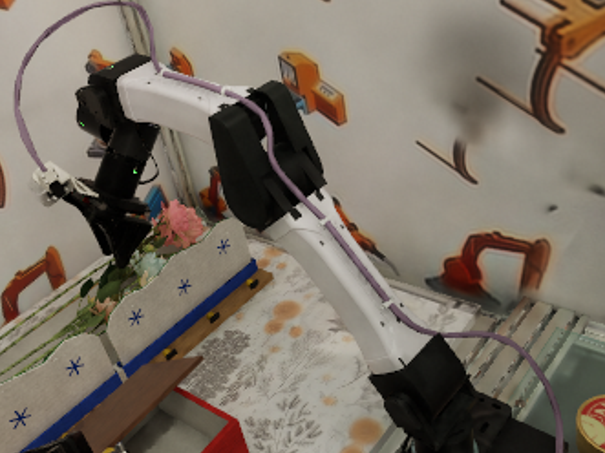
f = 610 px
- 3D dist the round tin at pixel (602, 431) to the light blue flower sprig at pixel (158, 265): 64 cm.
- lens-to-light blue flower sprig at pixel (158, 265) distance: 98 cm.
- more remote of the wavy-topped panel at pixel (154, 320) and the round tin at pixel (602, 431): The wavy-topped panel.
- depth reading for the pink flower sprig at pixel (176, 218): 107 cm.
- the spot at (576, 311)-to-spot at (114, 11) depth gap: 24 cm.
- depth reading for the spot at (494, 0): 74 cm.
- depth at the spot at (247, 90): 63 cm.
